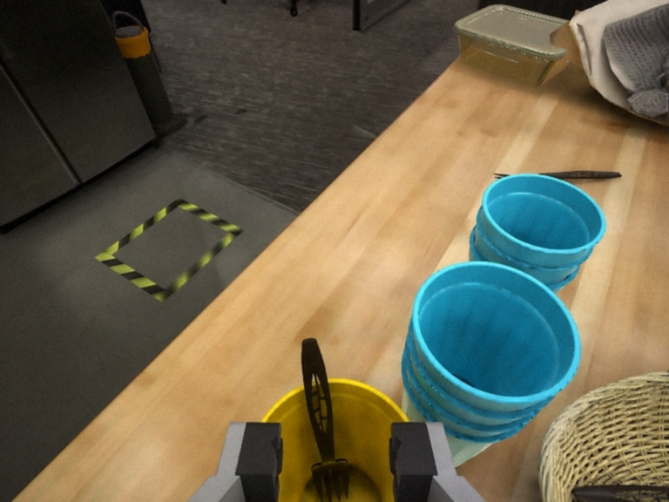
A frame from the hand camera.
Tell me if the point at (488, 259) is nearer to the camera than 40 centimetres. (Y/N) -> Y
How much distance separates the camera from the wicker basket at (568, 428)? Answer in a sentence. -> I'd say 27.2 centimetres.
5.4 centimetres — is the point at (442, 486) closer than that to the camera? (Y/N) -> N
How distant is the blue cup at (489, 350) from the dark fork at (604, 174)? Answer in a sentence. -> I'd say 39.4 centimetres.
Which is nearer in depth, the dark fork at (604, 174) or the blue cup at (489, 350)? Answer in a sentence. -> That would be the blue cup.
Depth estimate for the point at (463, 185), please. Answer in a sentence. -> The camera is 51.3 centimetres from the point at (463, 185).
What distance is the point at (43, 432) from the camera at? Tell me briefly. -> 127.0 centimetres from the camera.
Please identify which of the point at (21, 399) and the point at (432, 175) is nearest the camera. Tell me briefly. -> The point at (432, 175), it seems.
